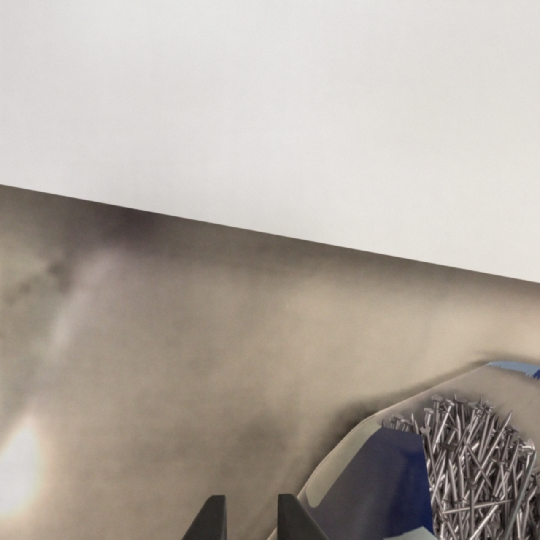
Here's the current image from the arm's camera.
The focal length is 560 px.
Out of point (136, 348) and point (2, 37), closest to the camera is point (2, 37).
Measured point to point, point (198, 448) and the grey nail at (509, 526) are 0.101 m apart.
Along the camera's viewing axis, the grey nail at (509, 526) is 0.177 m out.
